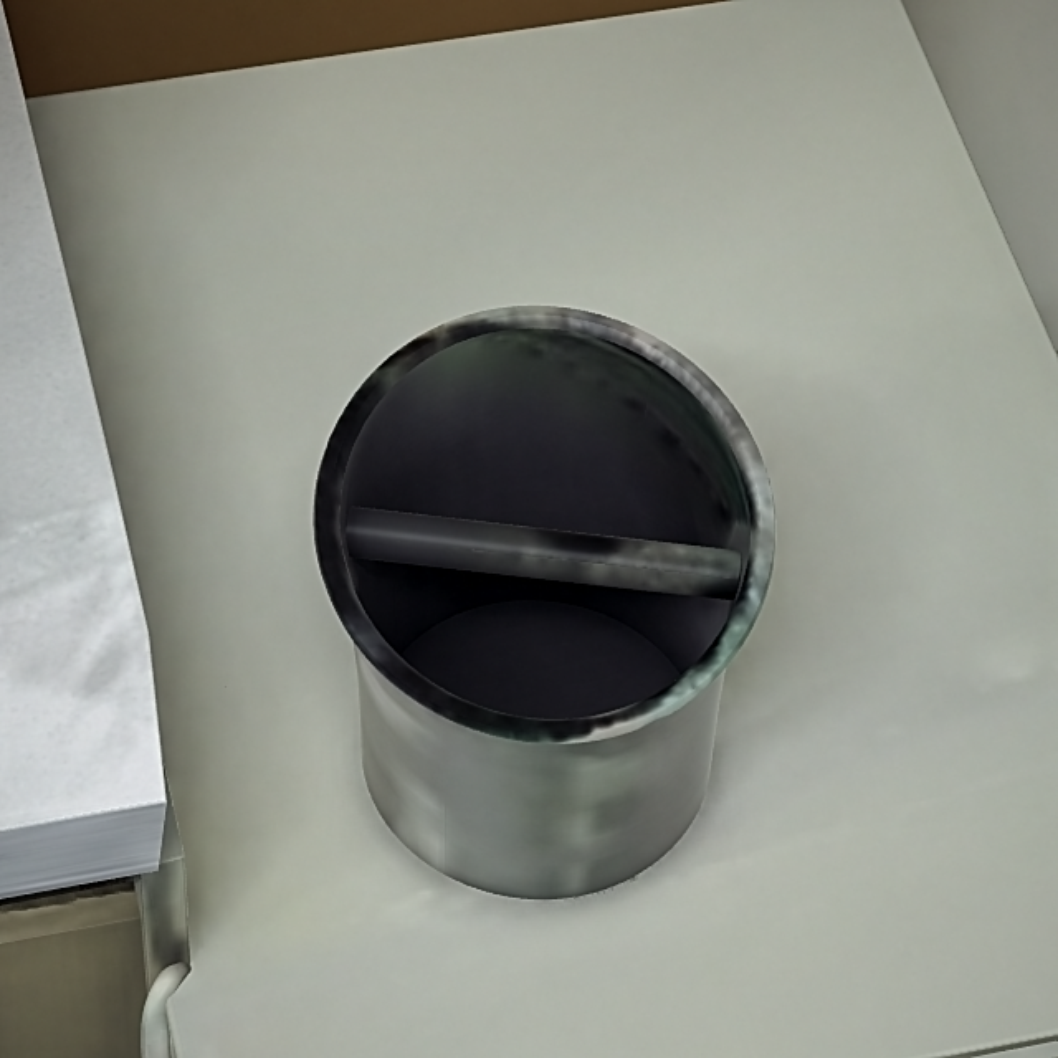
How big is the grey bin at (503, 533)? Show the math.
Physical size ~ 23.4 cm
Edges: (497, 307), (622, 882)
Size in the image = sqrt((622 - 497)**2 + (882 - 307)**2) = 588 px
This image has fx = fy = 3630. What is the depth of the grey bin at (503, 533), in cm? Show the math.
Depth = focal length * physical size / size in the image = 3630 * 23.4 / 588 = 144.5 cm
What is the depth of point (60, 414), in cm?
143.1
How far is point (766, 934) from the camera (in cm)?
144.5
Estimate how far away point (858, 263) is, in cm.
167.1
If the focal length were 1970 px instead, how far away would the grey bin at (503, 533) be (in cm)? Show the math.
Depth = focal length * physical size / size in the image = 1970 * 23.4 / 588 = 78.4 cm
